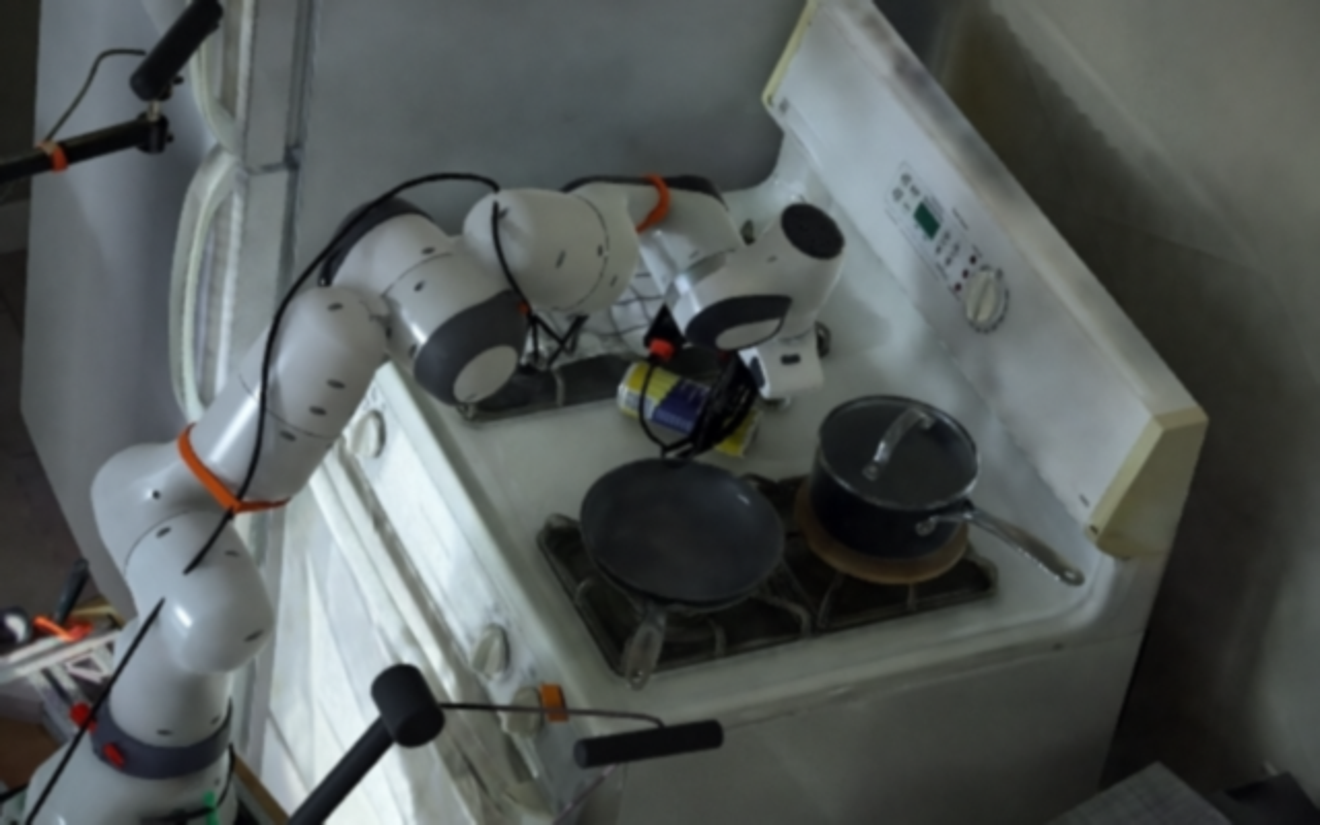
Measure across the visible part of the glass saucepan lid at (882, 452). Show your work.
Real size ≈ 16.9 cm
Endpoints: (816, 452), (977, 452)
Apparent size = 977 - 816 = 161 px
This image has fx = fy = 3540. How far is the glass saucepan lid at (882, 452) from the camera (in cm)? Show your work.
Distance = focal length × real size / apparent size = 3540 × 16.9 / 161 = 371.6 cm
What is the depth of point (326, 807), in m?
3.053
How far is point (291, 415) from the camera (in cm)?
311.9
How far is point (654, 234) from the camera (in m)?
3.473
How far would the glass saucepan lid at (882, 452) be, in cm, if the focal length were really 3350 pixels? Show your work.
Distance = focal length × real size / apparent size = 3350 × 16.9 / 161 = 351.6 cm
